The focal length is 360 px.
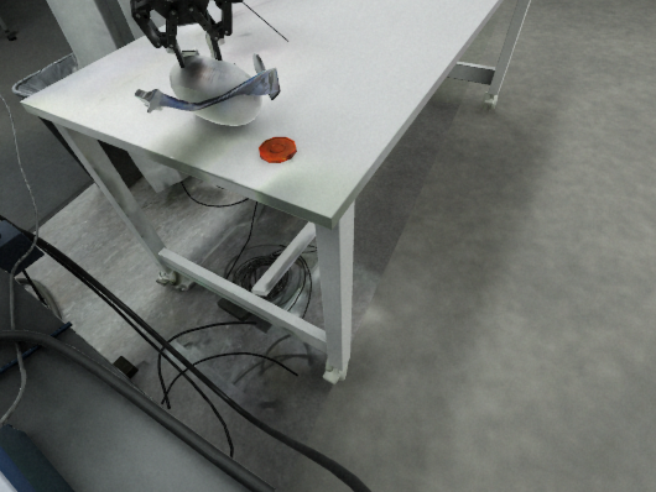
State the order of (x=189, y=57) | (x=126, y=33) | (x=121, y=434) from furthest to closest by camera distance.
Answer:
(x=126, y=33)
(x=189, y=57)
(x=121, y=434)

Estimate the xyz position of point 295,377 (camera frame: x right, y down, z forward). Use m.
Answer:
(-0.104, 0.412, 1.088)

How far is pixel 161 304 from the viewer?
127.4 cm

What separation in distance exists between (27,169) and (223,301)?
1.506m

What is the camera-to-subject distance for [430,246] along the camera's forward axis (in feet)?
4.603

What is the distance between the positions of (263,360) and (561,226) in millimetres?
1234

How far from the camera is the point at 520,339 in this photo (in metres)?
1.149

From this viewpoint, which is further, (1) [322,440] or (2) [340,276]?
(1) [322,440]

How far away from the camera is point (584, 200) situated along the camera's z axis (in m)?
1.526

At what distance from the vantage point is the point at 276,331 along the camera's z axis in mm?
1190

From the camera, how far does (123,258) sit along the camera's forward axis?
4.664 feet

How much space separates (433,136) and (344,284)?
55.80 inches

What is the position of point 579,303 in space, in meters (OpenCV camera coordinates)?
(0.828, 0.195, 1.224)

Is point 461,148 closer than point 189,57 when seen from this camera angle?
No

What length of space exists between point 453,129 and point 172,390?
1.737m

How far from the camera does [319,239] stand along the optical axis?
1.939 feet

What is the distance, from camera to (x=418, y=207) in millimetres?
1543
